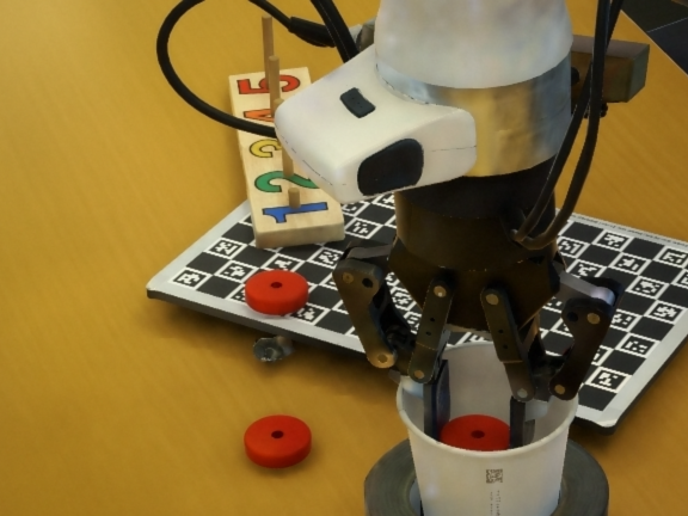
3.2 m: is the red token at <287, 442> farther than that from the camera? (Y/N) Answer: N
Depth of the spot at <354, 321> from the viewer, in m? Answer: 1.21 m
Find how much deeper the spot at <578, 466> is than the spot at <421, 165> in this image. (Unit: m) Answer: 0.19 m
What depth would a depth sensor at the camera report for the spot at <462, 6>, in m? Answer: 1.05 m
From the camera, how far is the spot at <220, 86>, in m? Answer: 1.69 m
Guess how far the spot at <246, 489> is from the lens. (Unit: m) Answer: 1.35 m
